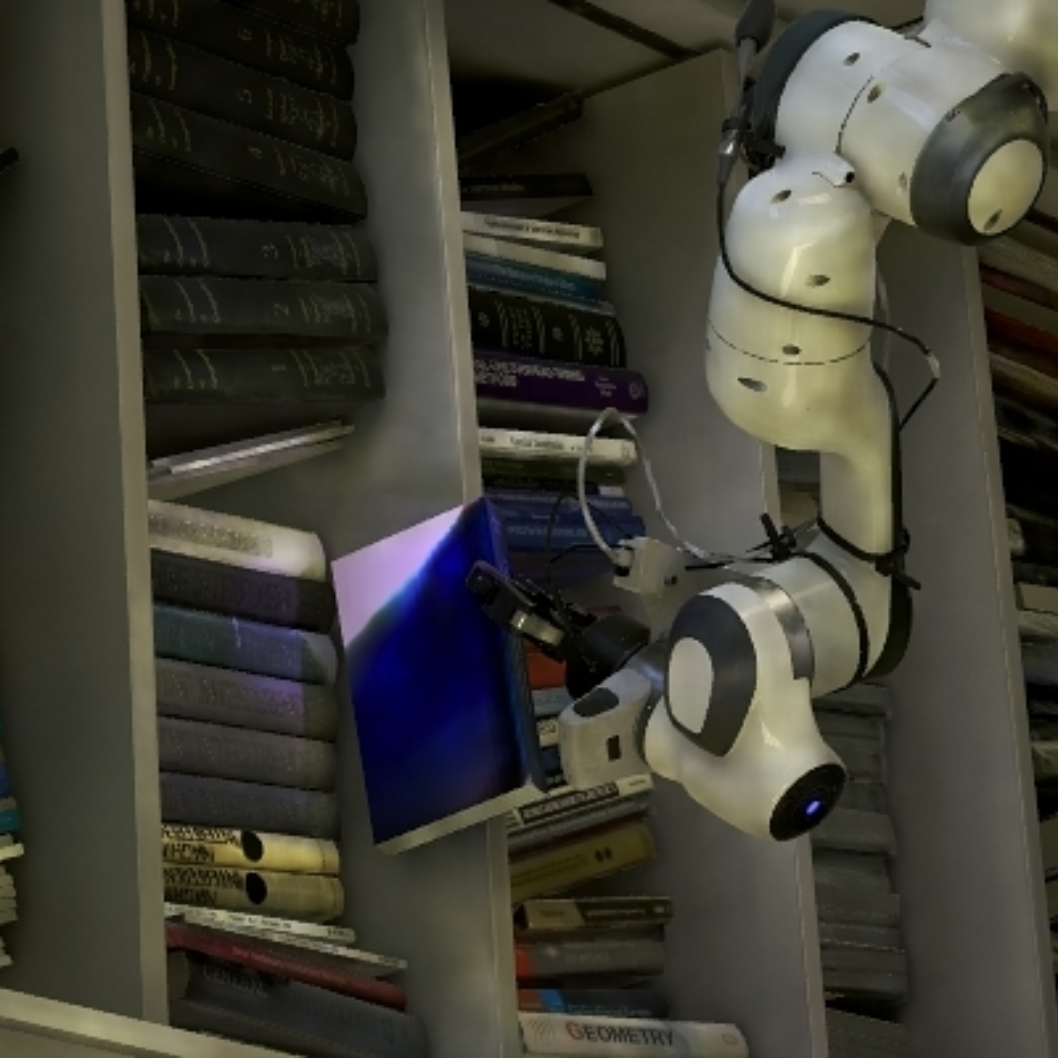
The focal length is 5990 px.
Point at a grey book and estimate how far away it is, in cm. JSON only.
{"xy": [247, 712], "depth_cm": 437.7}
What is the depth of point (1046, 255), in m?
5.371
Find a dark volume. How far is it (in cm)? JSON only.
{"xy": [252, 40], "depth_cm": 449.4}
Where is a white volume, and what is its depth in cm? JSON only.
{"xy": [302, 554], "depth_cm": 448.4}
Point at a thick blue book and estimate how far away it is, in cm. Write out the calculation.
Location: (443, 752)
Endpoints: (412, 526), (462, 827)
Size in the image = sqrt((462 - 412)^2 + (827 - 526)^2) = 305 px
True size: about 23.1 cm
Distance from the camera = focal length * true size / size in the image = 5990 * 23.1 / 305 = 453.7 cm
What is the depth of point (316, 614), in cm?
446.9
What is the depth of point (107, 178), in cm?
419.4
